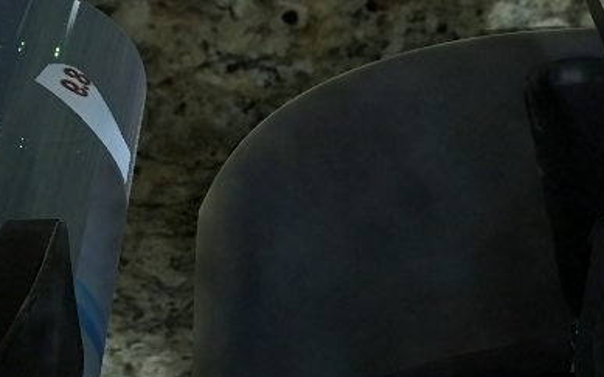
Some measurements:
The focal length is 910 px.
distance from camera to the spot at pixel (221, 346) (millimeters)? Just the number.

267

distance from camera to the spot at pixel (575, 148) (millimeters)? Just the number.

271

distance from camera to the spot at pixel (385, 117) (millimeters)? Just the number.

282

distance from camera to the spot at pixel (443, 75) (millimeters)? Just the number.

290

